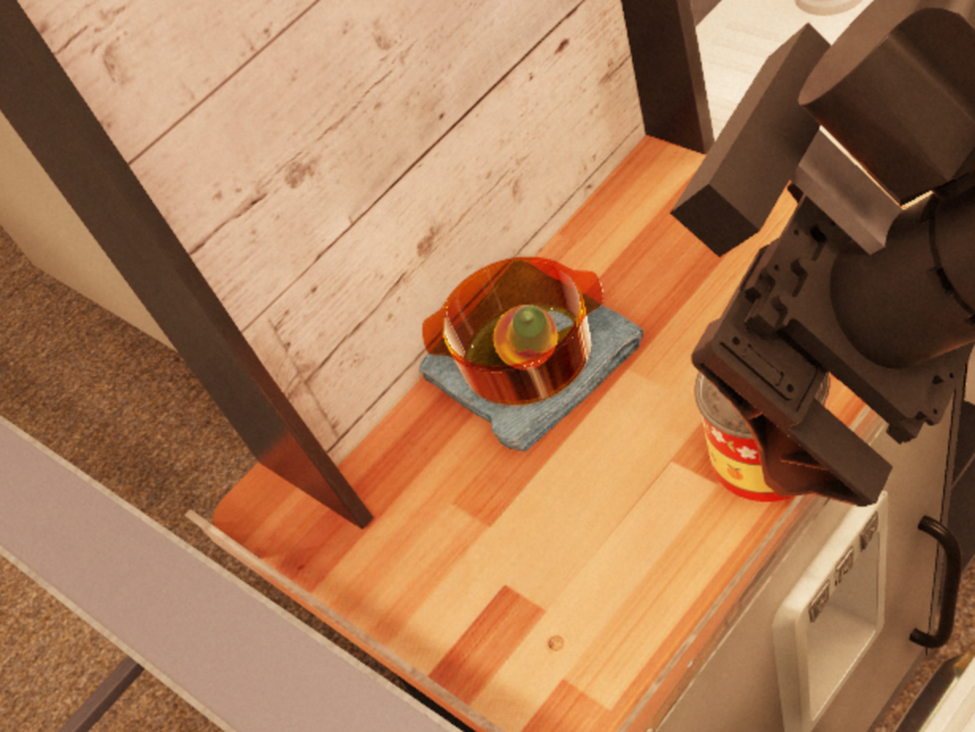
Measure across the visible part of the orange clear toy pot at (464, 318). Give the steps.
Physical size ≈ 8.7 cm
Edge pixels: (468, 384), (575, 270)
Size in pixels = √((575 - 468)² + (384 - 270)²) = 156 px
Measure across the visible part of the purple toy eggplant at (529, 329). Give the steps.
Physical size ≈ 3.7 cm
Edge pixels: (494, 344), (554, 320)
Size in pixels = √((554 - 494)² + (344 - 320)²) = 65 px
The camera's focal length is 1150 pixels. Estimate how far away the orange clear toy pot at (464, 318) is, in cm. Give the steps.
Depth = focal length · physical size / size in pixels = 1150 · 8.7 / 156 = 64.1 cm
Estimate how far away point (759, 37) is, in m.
0.792
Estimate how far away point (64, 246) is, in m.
1.444
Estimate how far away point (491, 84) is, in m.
0.627
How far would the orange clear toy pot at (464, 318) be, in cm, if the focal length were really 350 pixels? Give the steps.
Depth = focal length · physical size / size in pixels = 350 · 8.7 / 156 = 19.5 cm
